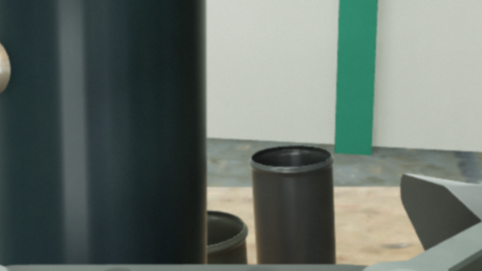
The side of the gripper that pixel (39, 173) is on is the left.
Among pixel (6, 13) and pixel (93, 232), the end effector's fingertips are closer to pixel (93, 232).
The remaining forward travel before the fingers are even with pixel (39, 173) is 57 mm.
